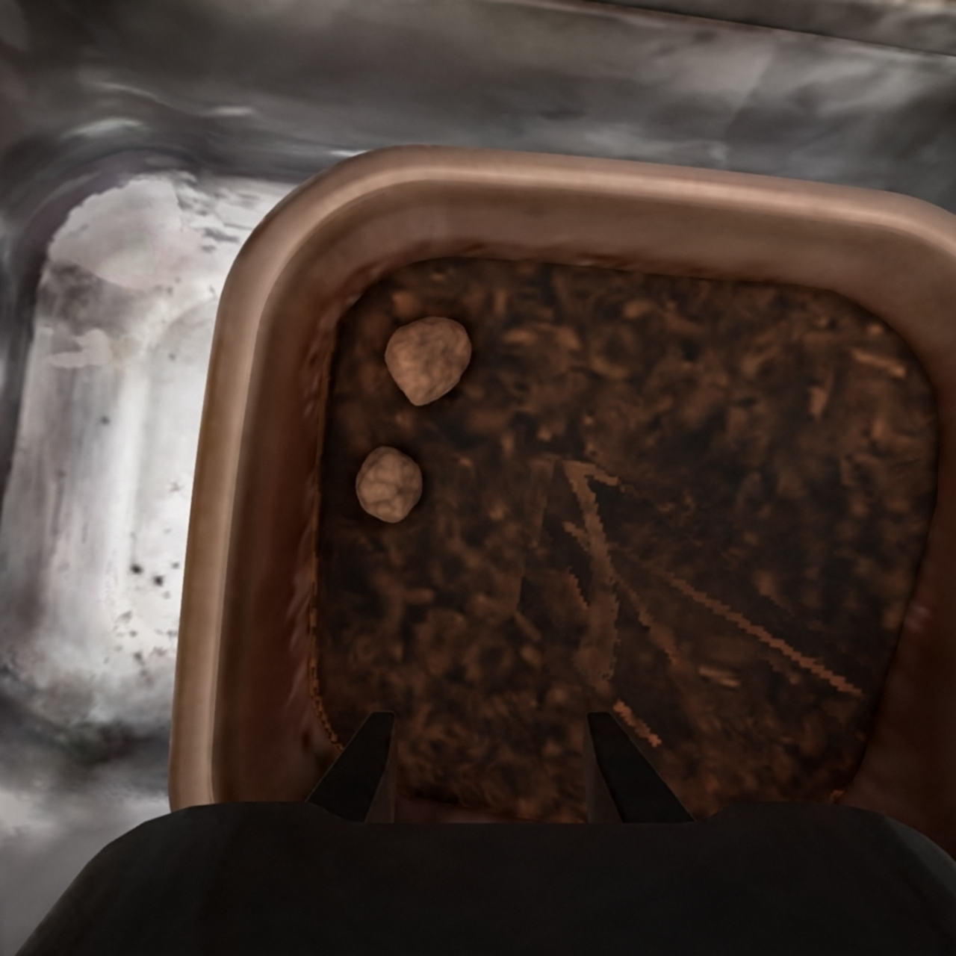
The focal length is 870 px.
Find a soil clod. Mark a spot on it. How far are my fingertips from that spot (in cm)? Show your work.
Where the fingertips would meet: at (490, 733), depth ≈ 15.1 cm
Soil clod: at (429, 350), depth ≈ 23.8 cm
Forward = object depth - fingertip depth = 23.8 - 15.1 = 8.7 cm
Right of the fingertips ≈ -1.6 cm
Down from the fingertips ≈ -8.0 cm
Distance = sqrt(forward^2 + right^2 + down^2) = sqrt(8.7^2 + (-1.6)^2 + (-8.0)^2) = 11.9 cm
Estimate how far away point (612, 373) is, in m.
0.26
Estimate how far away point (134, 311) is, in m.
0.40
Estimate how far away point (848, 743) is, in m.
0.25
